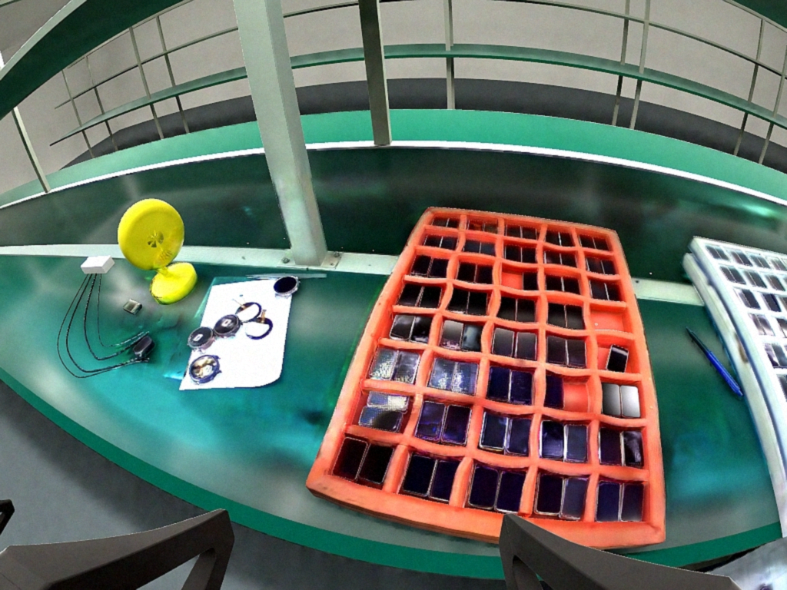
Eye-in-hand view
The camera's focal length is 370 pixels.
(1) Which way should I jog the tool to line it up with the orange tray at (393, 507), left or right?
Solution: right
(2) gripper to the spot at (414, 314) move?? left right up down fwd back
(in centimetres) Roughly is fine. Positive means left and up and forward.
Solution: [-4, 3, 36]
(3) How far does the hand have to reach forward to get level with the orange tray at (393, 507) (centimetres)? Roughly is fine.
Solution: 18
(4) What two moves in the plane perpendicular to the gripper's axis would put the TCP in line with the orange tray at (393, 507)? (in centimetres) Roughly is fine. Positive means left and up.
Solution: [-1, -12]
